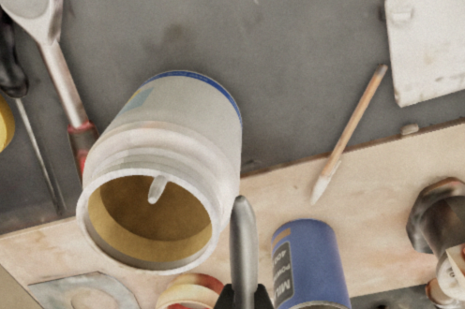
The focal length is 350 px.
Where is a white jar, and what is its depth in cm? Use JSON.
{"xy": [173, 112], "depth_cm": 22.4}
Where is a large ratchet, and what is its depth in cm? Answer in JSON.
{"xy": [25, 1], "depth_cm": 25.9}
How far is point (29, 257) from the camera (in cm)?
41.9
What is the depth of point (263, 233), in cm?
39.8
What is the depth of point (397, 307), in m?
0.49
